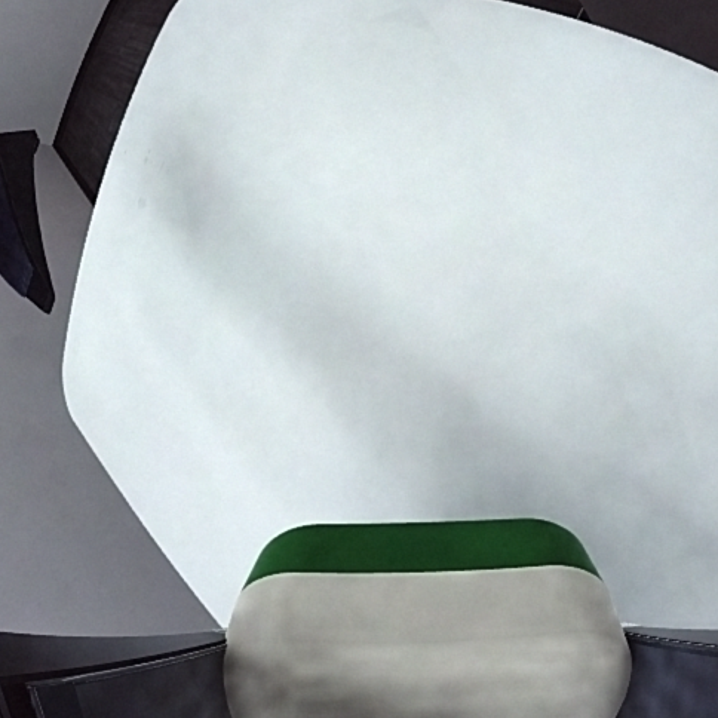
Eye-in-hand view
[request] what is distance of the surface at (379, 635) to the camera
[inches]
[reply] Approximately 2.9 inches
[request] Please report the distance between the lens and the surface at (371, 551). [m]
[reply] Approximately 0.097 meters
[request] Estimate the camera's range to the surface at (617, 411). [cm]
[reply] Approximately 15.8 centimeters
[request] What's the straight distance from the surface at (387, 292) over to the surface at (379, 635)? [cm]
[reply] Approximately 16.2 centimeters
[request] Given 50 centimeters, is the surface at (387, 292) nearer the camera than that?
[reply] Yes
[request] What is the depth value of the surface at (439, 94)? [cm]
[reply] Approximately 19.4 centimeters
